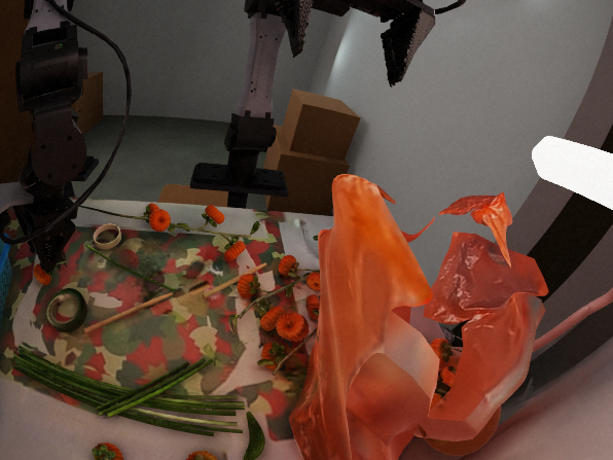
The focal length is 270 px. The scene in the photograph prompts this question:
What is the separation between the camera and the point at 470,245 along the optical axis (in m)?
0.283

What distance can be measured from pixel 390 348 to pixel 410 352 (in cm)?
1.1

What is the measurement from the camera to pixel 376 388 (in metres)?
0.132

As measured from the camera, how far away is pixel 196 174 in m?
0.522

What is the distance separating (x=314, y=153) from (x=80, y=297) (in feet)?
4.862

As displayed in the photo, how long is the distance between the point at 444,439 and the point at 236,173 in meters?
0.554

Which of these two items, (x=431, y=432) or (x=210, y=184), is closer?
(x=431, y=432)

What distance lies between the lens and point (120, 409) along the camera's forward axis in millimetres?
190

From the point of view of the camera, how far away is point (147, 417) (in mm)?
201

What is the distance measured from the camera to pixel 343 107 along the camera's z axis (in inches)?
61.79

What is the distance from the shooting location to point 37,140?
13.6 centimetres

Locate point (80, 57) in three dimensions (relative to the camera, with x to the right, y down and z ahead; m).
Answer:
(-0.240, -0.183, 0.173)

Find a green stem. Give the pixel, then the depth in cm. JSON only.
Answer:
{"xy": [233, 413], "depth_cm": 23.7}

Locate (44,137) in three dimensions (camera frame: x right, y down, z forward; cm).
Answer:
(-21.9, -7.8, 14.1)

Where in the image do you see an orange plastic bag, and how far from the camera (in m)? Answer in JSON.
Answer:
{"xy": [369, 268], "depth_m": 0.141}

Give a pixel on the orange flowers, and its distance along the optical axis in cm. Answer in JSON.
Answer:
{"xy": [271, 317], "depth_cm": 30.5}

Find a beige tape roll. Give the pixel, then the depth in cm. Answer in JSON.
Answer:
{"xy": [113, 226], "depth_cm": 37.3}

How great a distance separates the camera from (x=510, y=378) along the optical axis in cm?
17.3

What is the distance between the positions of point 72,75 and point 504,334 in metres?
0.507

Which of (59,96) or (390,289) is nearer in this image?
(390,289)

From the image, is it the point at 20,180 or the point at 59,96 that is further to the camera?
the point at 59,96
